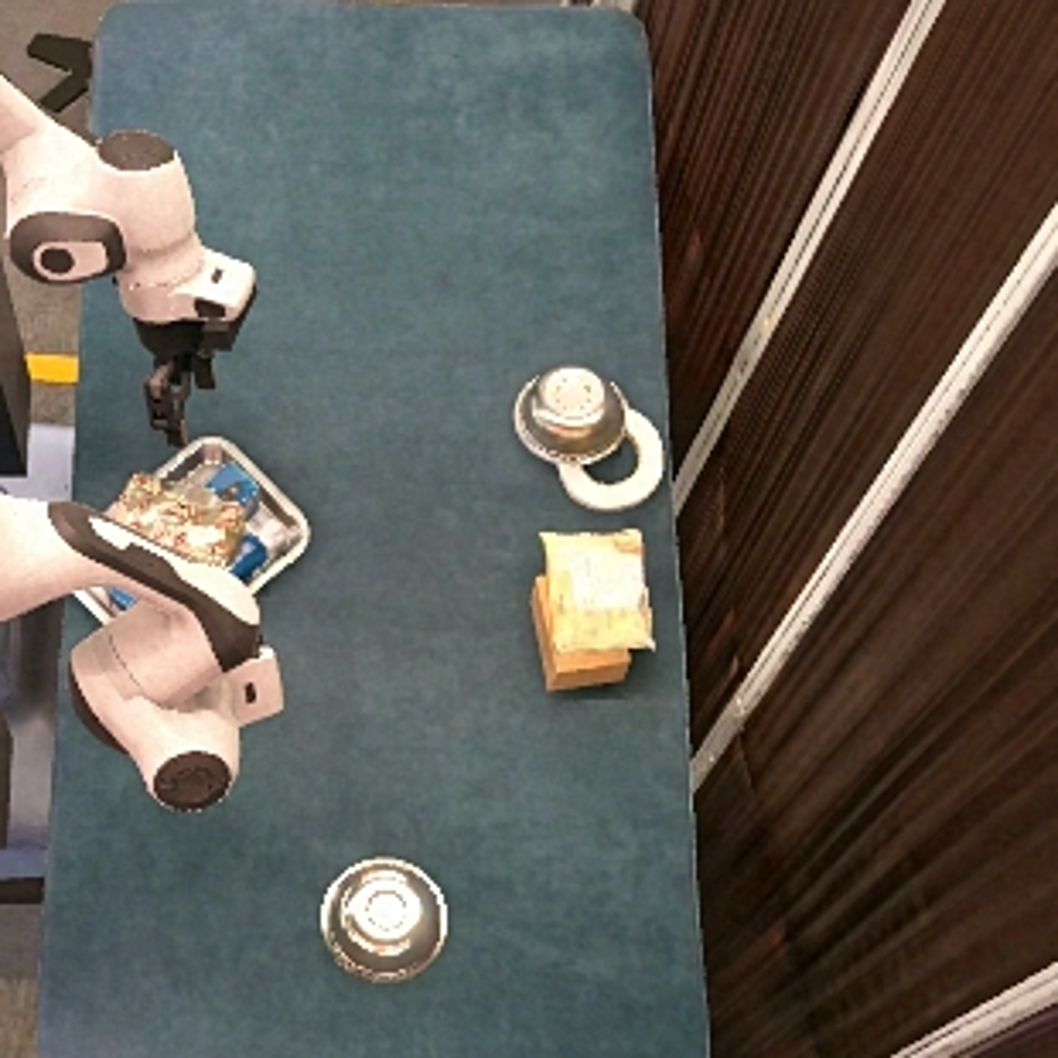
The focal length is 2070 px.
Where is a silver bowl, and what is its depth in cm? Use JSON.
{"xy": [394, 906], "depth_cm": 212.7}
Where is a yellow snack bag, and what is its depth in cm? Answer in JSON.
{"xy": [595, 568], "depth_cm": 223.9}
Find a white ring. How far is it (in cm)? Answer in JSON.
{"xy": [598, 493], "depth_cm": 234.4}
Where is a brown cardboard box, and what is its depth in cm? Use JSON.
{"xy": [571, 667], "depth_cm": 221.5}
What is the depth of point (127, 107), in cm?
252.7
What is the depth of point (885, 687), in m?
1.911
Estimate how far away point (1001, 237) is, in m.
1.568
